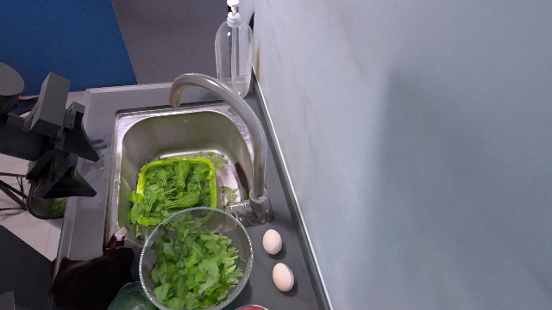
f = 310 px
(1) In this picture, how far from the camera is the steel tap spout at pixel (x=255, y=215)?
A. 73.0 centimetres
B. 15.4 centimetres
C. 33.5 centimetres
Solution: A
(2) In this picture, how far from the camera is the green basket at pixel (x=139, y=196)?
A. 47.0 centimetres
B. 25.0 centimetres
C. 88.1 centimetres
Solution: C
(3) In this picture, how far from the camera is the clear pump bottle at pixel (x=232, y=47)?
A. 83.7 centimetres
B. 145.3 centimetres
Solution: A
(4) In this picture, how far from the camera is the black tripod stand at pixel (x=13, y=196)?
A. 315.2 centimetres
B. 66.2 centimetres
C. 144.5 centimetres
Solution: C
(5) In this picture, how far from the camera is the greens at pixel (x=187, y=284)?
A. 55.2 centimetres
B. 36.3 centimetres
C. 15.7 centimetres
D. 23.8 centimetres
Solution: A
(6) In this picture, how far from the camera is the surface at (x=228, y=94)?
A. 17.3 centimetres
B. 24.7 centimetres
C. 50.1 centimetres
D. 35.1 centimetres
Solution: C
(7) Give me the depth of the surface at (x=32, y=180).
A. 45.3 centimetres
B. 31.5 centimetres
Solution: A
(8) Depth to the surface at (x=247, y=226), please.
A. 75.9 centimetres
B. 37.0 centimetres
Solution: A
